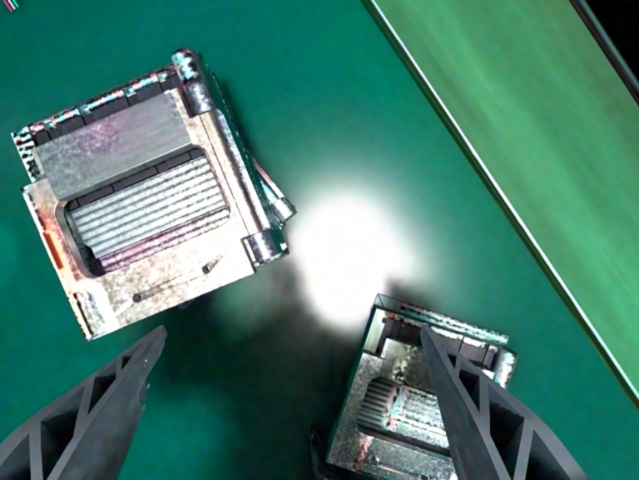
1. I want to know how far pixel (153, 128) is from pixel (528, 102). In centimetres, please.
around 18.6 cm
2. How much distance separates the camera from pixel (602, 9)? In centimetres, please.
around 19.6 cm
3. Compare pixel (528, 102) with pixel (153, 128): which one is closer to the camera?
pixel (153, 128)
